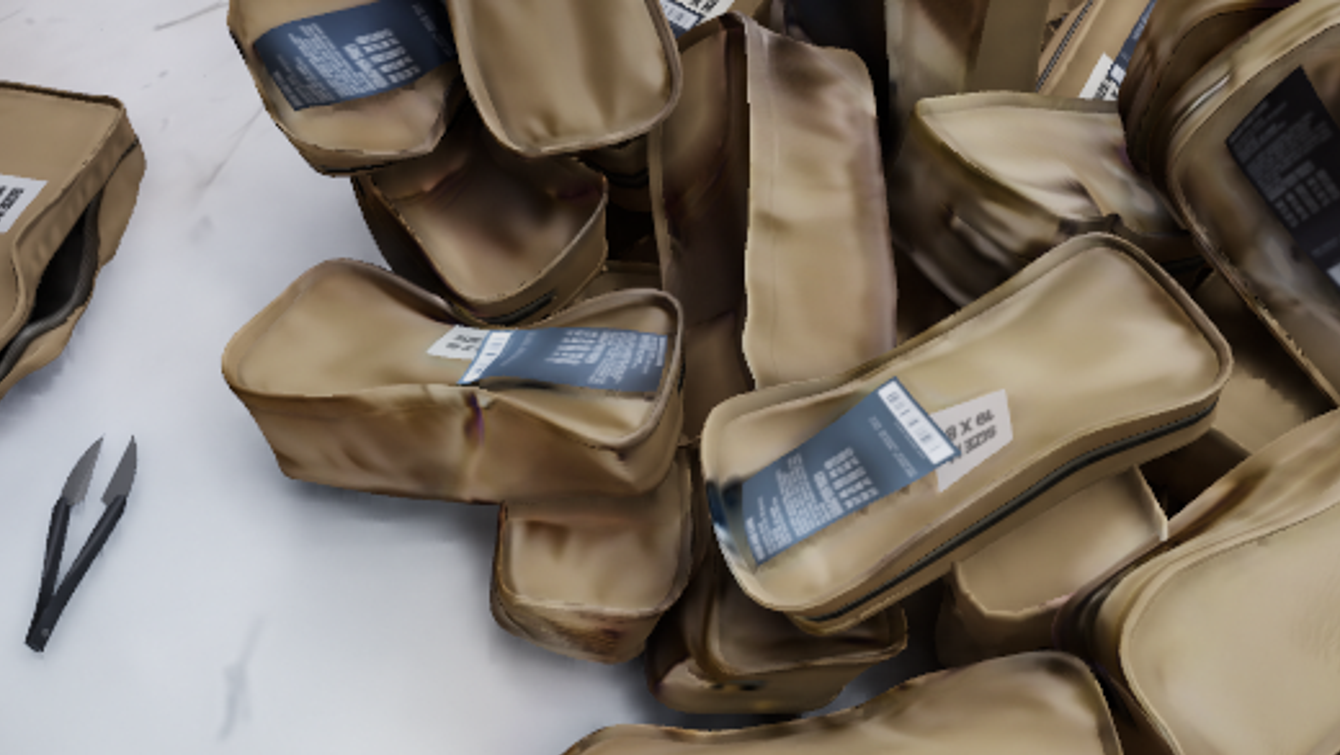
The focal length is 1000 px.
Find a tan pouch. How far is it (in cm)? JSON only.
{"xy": [841, 465], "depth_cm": 34.9}
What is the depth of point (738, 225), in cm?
41.6
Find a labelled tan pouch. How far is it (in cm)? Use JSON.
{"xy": [349, 356], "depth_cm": 42.5}
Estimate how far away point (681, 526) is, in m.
0.402
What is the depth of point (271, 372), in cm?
41.2
